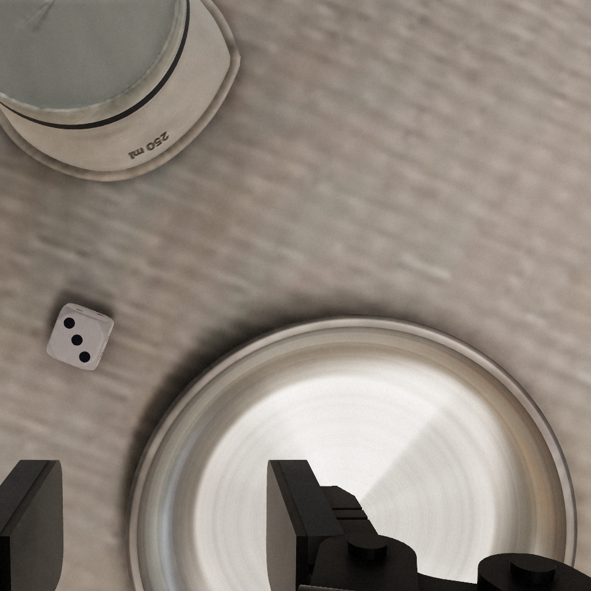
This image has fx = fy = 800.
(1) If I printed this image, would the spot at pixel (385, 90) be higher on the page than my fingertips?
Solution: Yes.
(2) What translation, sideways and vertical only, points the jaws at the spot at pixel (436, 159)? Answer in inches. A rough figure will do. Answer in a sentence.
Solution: Pointing the fingers straight at the spot at pixel (436, 159) calls for a shift of 3 in right and 3 in up.
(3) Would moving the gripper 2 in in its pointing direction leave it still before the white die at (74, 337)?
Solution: Yes.
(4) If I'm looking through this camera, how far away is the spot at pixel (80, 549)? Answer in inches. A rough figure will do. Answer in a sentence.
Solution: The spot at pixel (80, 549) has a depth from the camera of 10 in.
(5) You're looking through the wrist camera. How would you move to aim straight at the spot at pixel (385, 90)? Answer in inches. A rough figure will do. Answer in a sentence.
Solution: Lining the jaws up with the spot at pixel (385, 90) requires a translation of 3 in right and 4 in up.
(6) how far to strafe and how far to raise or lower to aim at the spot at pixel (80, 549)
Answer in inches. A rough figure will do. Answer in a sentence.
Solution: To aim the arm at the spot at pixel (80, 549), jog it 1 in left and 2 in down.
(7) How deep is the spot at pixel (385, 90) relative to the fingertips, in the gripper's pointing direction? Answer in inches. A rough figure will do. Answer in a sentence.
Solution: The axial distance from the jaws to the spot at pixel (385, 90) is 5 in.
